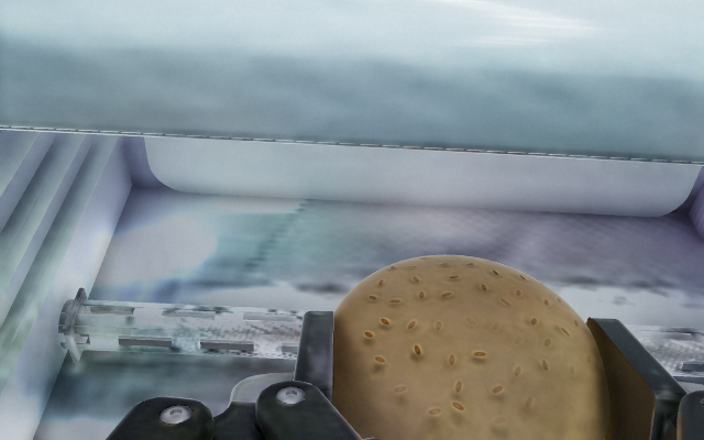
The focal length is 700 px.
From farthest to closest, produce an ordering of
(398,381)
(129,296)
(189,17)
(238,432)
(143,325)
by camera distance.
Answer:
(129,296), (143,325), (398,381), (238,432), (189,17)

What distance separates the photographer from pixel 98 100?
0.228 ft

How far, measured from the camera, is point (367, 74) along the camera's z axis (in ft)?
0.220

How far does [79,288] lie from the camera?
232 mm

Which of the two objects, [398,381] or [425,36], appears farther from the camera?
[398,381]

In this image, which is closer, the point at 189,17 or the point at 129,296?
the point at 189,17

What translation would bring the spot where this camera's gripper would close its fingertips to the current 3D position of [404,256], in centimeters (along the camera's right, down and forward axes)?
(-0.4, -1.5, 10.6)

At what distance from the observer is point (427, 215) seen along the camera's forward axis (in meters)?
0.295

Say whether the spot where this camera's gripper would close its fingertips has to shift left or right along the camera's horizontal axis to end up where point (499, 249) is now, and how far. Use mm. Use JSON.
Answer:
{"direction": "right", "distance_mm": 35}

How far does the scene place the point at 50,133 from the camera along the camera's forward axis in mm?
210

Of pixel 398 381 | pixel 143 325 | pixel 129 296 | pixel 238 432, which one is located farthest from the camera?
pixel 129 296

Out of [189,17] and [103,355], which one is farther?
[103,355]

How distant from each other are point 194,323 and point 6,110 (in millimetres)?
163

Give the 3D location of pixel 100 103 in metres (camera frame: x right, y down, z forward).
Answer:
(-0.025, -0.012, 0.070)

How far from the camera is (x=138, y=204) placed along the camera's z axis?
0.290m

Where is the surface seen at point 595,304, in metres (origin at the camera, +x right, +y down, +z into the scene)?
(0.091, 0.032, 0.262)

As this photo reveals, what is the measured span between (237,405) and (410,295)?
0.048 meters

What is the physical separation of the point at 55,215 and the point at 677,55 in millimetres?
196

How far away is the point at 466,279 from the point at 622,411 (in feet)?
0.138

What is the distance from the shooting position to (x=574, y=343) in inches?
5.90

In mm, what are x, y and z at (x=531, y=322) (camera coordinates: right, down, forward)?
(39, 22, 150)

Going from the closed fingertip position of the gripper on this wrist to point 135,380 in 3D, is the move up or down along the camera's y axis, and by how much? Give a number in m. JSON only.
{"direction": "down", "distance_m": 0.022}

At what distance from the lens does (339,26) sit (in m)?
0.065

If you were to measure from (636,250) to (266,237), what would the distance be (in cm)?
15.1

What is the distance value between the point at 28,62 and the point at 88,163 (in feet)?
0.599

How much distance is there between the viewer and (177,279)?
10.22 inches

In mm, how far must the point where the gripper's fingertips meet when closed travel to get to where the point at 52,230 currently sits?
127
